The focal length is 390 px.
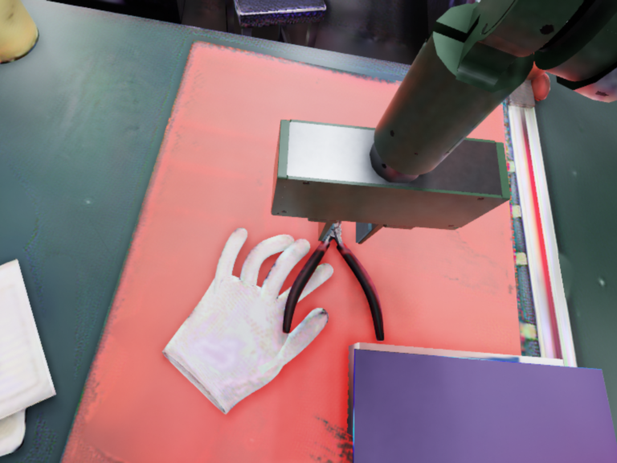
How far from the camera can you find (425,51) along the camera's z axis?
0.167 m

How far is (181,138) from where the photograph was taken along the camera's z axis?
0.450 meters

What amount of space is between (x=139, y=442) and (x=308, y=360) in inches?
6.58

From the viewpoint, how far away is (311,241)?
429 mm

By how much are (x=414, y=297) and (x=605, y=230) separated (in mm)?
274

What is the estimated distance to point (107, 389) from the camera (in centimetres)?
34.7

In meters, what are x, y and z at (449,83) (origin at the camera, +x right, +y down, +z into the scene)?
(0.057, -0.060, 0.160)

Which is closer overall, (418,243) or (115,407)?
(115,407)

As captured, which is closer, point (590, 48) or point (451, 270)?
point (590, 48)

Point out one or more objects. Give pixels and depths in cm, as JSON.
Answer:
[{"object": "white glove", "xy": [218, 340], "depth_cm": 36.9}]

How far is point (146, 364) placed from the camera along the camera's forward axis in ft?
1.180

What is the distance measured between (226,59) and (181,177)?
181mm

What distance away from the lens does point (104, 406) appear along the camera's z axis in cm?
34.2

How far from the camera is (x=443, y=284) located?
1.428 ft

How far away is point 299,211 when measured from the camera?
294mm

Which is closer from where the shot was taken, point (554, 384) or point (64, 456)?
point (64, 456)

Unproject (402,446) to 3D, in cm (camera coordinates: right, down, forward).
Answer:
(7.9, 18.1, 33.0)

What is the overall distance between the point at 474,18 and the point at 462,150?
0.380ft
